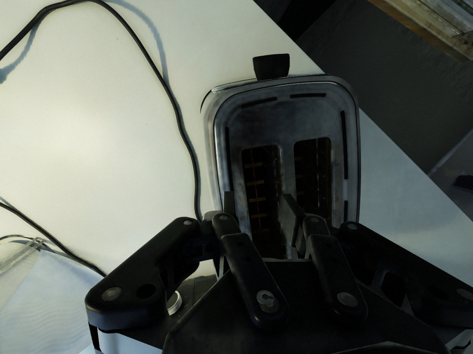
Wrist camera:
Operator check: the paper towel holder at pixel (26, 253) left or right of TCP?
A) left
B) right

A

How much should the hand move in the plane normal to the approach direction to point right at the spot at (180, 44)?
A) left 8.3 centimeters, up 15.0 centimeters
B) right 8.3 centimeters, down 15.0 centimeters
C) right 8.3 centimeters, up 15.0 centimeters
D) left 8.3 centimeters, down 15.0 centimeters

A

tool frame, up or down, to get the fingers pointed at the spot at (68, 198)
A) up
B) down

B

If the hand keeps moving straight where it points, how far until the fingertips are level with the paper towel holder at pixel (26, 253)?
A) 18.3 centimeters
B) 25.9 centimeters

A

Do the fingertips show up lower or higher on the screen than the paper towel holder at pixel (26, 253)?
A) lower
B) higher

B

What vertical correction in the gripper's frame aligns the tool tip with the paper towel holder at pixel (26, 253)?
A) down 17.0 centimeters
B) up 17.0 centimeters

A

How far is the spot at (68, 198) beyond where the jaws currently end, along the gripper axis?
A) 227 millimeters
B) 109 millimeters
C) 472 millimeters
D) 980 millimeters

A

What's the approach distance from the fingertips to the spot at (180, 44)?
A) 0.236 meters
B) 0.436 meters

A

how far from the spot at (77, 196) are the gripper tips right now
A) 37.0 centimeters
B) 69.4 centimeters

A

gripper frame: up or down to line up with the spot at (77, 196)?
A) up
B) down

B

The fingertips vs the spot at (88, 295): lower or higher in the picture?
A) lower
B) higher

B

